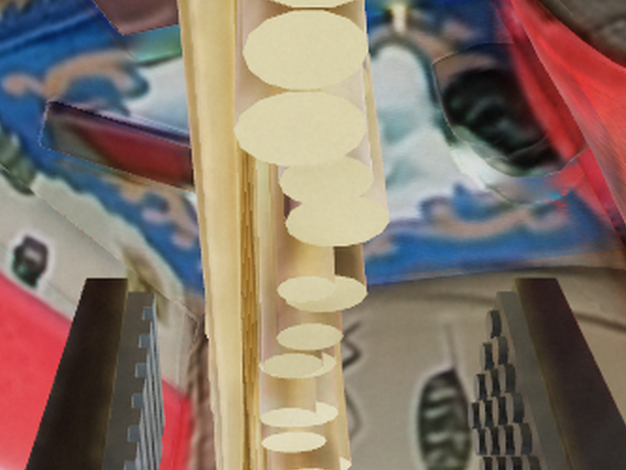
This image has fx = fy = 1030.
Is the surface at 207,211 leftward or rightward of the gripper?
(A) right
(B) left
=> (B) left
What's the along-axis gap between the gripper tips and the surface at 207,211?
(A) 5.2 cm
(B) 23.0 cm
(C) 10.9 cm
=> (A) 5.2 cm
